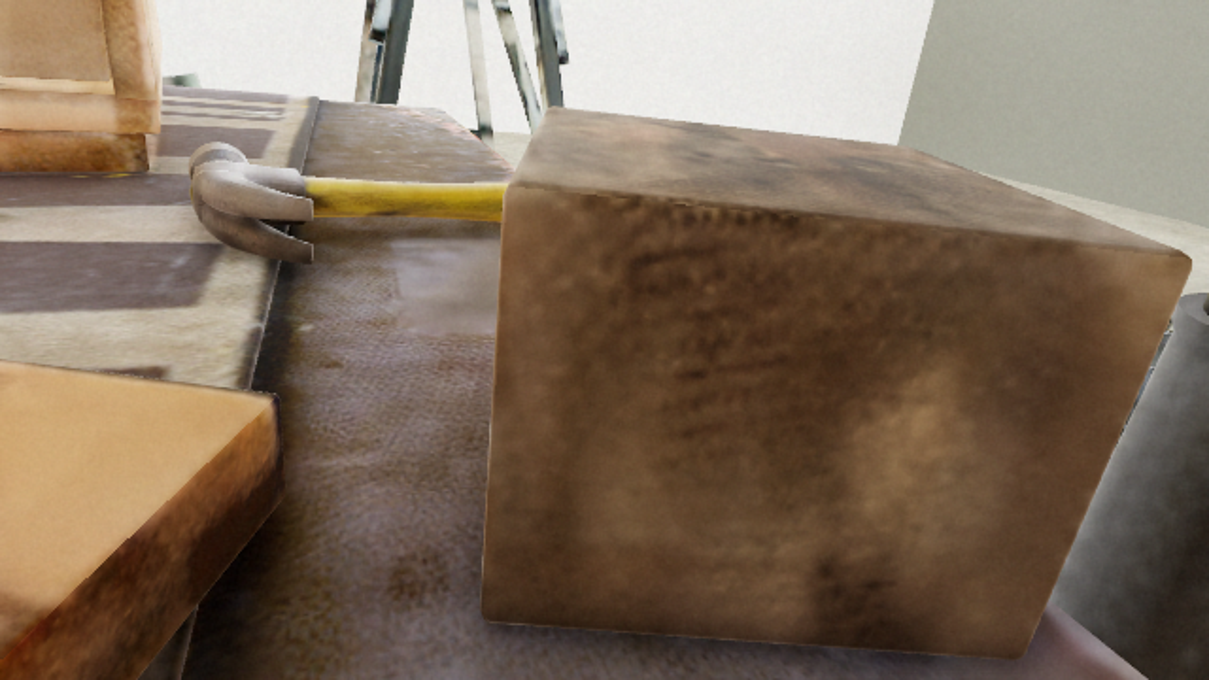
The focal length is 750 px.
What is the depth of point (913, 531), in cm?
10.2
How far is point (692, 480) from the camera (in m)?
0.098
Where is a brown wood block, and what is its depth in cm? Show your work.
Location: (824, 329)
Opposite edges: (493, 362), (1131, 408)
Apparent span = sqrt((1131 - 493)^2 + (408 - 362)^2) = 640 px
Actual span ≈ 8.1 cm
Depth = focal length * actual span / apparent span = 750 * 8.1 / 640 = 9.5 cm
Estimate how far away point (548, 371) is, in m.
0.092
